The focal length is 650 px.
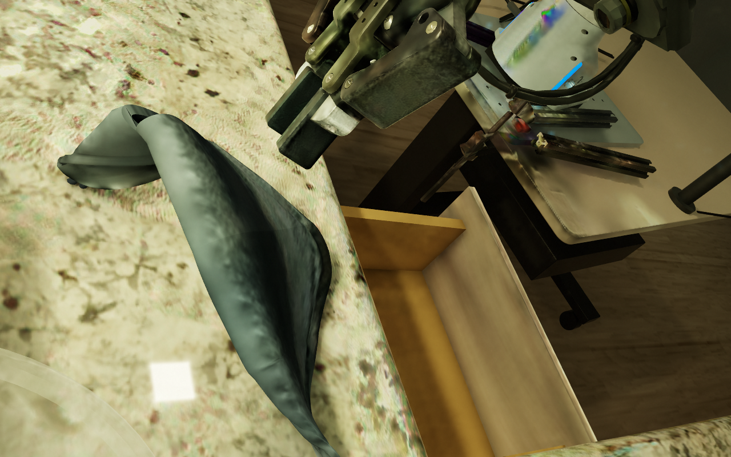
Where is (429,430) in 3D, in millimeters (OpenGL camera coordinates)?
(63, -197, -635)

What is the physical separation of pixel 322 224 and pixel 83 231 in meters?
0.168

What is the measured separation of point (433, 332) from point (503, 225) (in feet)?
2.917

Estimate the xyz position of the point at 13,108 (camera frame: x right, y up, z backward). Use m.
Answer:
(-0.211, 0.072, -0.392)

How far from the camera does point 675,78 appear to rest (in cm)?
178.7

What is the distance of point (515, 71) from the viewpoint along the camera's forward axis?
1.067 meters

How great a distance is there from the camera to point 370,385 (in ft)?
1.347

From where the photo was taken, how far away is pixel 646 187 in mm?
1200

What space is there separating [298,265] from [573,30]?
2.573 ft

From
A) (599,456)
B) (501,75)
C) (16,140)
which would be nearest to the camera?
(16,140)

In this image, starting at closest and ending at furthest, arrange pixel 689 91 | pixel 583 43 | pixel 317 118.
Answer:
pixel 317 118
pixel 583 43
pixel 689 91

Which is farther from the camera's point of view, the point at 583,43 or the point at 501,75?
the point at 501,75

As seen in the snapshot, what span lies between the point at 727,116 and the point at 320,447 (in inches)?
74.55

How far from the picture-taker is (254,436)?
348 mm

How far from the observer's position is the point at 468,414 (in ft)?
2.215

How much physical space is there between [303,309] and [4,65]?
24.2 centimetres

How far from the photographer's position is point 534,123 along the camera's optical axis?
1.059 m

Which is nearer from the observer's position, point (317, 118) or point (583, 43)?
point (317, 118)

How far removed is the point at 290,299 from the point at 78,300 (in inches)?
4.43

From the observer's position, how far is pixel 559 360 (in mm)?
2066

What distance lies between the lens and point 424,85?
0.280 metres

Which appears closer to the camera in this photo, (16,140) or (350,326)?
(16,140)

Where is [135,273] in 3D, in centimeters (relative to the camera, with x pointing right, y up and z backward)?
(-13.0, -2.6, -36.9)
